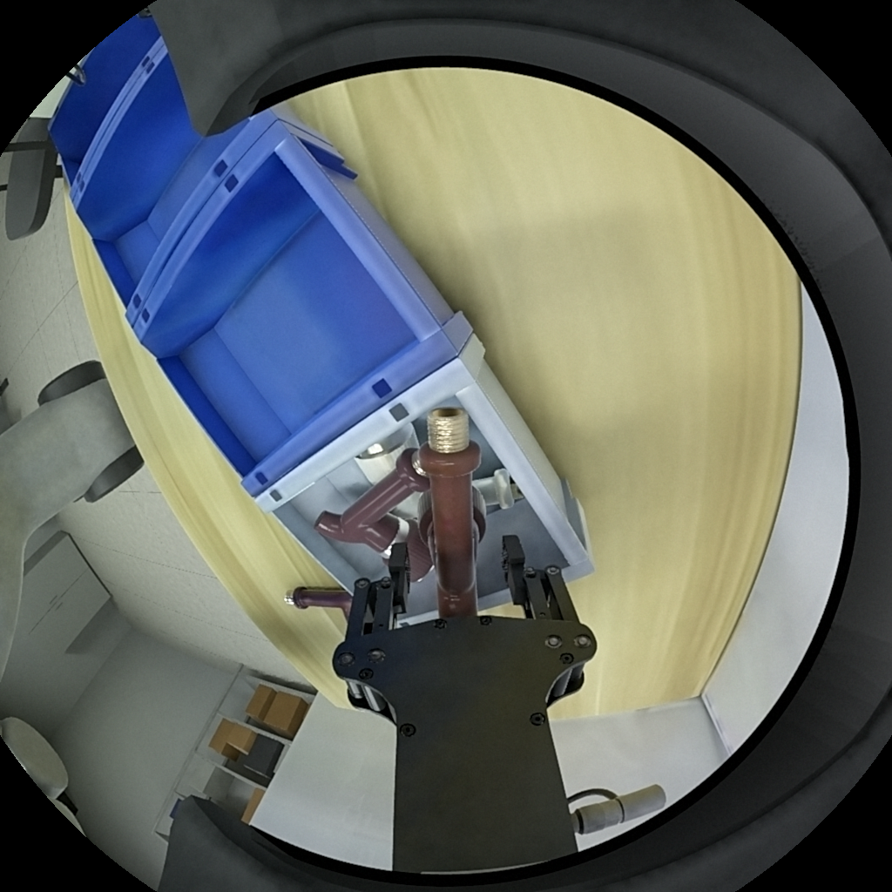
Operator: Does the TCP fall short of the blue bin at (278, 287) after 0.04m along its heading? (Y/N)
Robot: Y
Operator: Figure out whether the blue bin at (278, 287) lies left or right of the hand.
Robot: left
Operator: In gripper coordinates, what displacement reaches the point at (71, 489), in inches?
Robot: 16in to the left; 1in down; 3in forward
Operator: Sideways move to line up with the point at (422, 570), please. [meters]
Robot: 0.02m to the left
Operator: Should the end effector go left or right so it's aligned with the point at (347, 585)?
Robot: left
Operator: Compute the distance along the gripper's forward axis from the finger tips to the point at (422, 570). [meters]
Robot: roughly 0.03m
